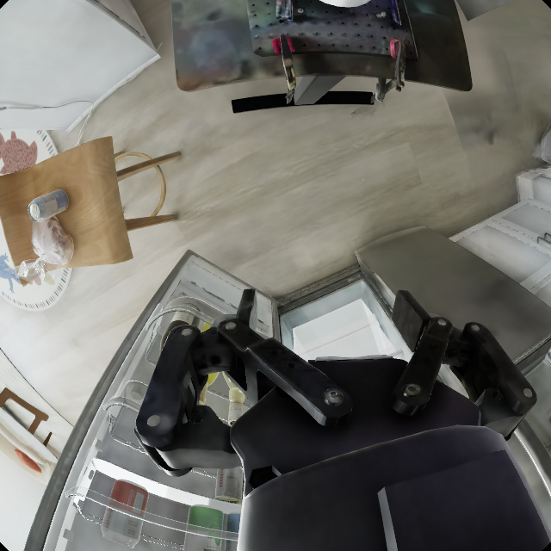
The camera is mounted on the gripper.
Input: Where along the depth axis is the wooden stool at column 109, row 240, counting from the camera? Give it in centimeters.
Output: About 62.4 cm.
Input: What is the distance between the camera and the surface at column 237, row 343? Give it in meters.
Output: 0.100 m, roughly.
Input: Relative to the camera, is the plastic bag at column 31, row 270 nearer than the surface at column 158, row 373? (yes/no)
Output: no
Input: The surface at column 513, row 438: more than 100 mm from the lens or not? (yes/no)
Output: yes
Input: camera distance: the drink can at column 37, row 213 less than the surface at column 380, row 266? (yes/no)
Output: yes
